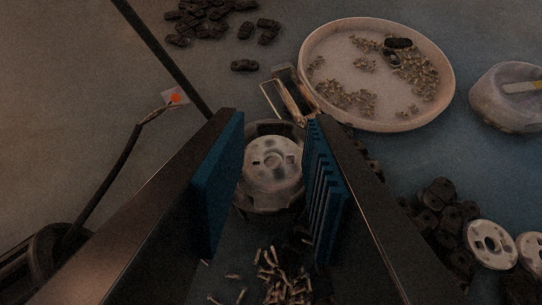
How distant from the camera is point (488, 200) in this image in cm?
13.3

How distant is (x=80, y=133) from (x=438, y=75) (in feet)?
0.90

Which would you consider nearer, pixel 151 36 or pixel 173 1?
pixel 151 36

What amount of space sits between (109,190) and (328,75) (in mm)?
174

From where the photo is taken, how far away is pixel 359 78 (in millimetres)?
177

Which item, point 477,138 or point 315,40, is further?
point 315,40

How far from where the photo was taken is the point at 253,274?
0.12m

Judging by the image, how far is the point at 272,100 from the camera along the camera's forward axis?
0.17 metres

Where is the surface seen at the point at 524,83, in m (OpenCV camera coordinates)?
(0.167, -0.045, 0.146)

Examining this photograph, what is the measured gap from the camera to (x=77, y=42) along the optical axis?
199 millimetres

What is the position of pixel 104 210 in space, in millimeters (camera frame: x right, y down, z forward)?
(-98, 34, 130)

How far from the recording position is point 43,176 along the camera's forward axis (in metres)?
0.14

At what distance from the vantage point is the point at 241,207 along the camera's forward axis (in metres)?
0.09

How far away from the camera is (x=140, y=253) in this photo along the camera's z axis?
26 millimetres

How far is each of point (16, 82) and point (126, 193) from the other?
0.484ft

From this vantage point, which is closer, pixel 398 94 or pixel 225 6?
pixel 398 94

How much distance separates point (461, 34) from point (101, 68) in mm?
322
